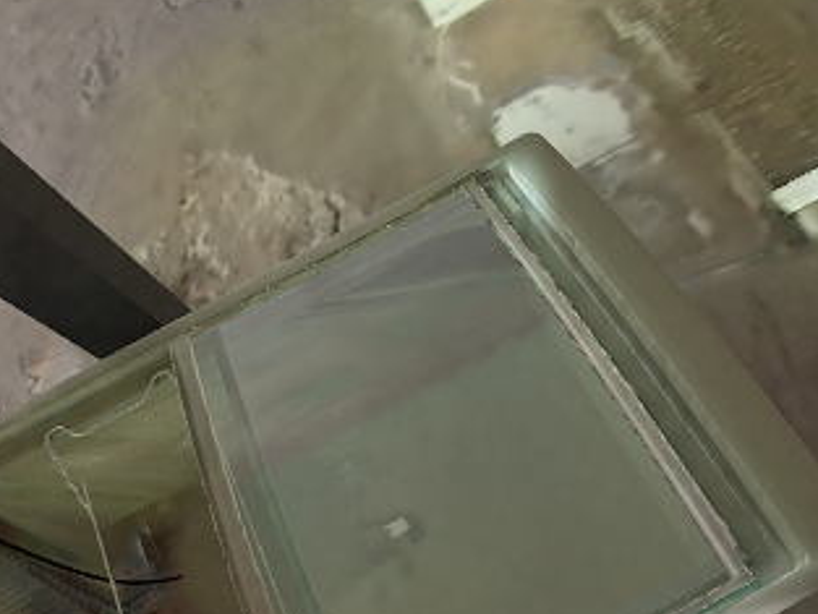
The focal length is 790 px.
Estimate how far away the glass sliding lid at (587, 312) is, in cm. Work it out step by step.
Actual size ≈ 60.1 cm
Edge pixels: (491, 175), (762, 561)
Apparent size = √((762 - 491)² + (561 - 175)²) = 472 px
Distance = focal length · actual size / apparent size = 790 · 60.1 / 472 = 100.6 cm
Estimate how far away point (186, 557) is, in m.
1.414
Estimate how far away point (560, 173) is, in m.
1.073
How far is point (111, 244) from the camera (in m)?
1.458
